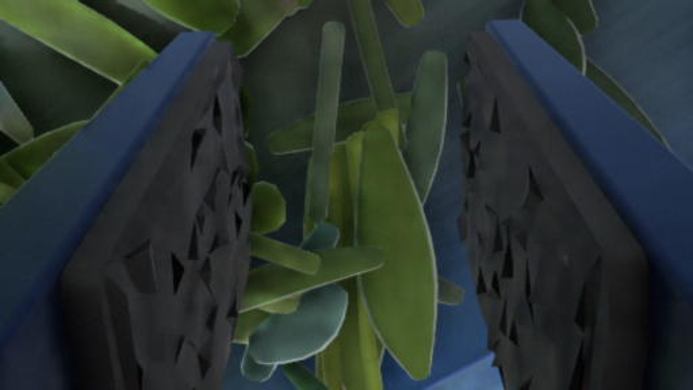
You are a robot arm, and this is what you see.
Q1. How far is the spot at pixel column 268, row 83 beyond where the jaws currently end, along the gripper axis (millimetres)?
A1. 16 millimetres.

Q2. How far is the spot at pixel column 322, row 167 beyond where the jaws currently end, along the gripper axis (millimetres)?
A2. 10 millimetres.

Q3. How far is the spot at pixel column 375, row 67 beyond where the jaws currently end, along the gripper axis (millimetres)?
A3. 14 millimetres.

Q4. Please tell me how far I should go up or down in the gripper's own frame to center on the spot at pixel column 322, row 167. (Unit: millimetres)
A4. 7 millimetres down.

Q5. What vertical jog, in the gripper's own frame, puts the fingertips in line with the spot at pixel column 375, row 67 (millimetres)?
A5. 5 millimetres up.

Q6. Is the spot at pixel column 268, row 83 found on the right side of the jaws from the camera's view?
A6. No.

